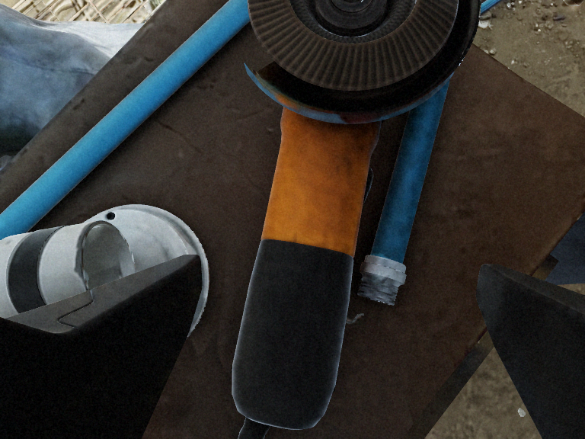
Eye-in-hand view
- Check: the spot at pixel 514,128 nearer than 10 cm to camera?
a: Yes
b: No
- b: No
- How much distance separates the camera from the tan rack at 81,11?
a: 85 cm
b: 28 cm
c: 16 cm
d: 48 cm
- a: 85 cm
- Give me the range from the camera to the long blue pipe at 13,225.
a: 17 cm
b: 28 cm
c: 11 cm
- b: 28 cm
